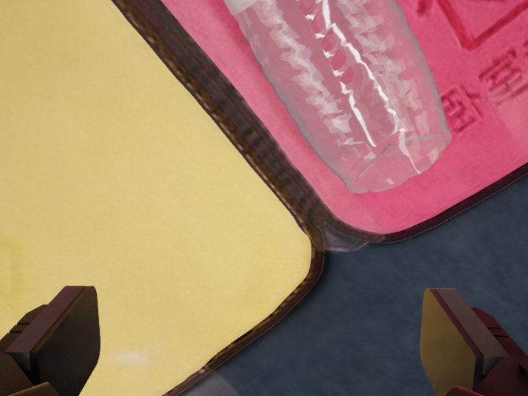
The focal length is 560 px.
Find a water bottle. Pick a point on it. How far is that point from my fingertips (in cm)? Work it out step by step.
Where the fingertips would meet: pixel (259, 310), depth ≈ 15.3 cm
Water bottle: pixel (346, 95), depth ≈ 23.7 cm
Ahead = object depth - fingertip depth = 23.7 - 15.3 = 8.4 cm
Right of the fingertips ≈ 3.6 cm
Down from the fingertips ≈ -7.5 cm
Distance = sqrt(ahead^2 + right^2 + down^2) = sqrt(8.4^2 + 3.6^2 + (-7.5)^2) = 11.8 cm
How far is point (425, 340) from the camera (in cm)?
14.3
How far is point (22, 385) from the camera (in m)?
0.10
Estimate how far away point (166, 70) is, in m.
0.30
